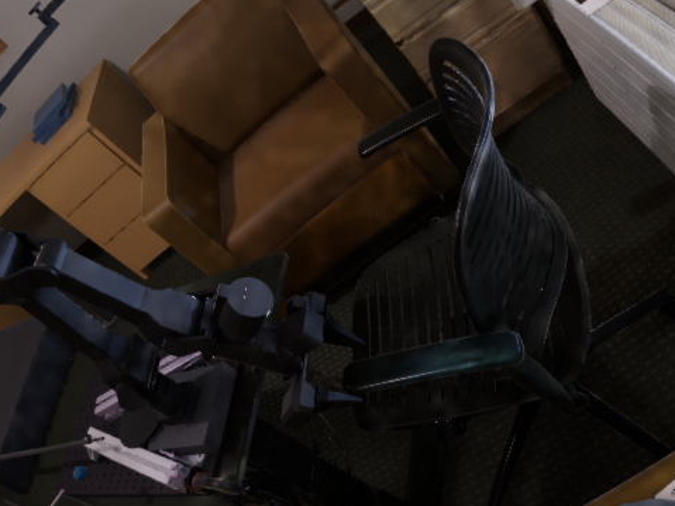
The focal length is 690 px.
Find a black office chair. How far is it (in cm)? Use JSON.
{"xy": [516, 234], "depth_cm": 98.1}
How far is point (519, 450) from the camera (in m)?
1.37
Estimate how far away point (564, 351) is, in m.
1.07
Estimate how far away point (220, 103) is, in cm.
228.1
